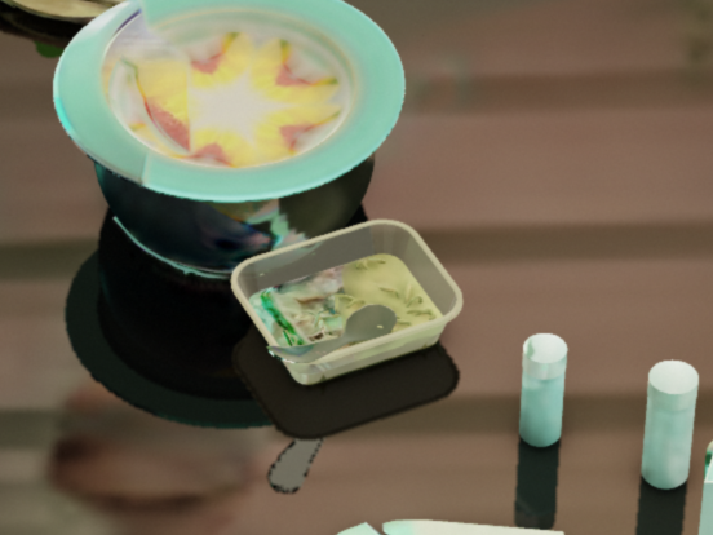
Query: What's the range from the camera to the clear food container at (x=311, y=260)? Tell me briefly.
Result: It's roughly 9.0 feet from the lens.
Query: distance from camera to the spot at (x=479, y=389)? Tell me briefly.
Result: Approximately 8.8 feet.
Query: If I'm looking through this camera, how far away is the spot at (x=79, y=233)? Tell me briefly.
Result: About 9.1 feet.
Query: distance camera the spot at (x=299, y=220)
Tell me briefly.
Result: Its depth is about 8.9 feet.
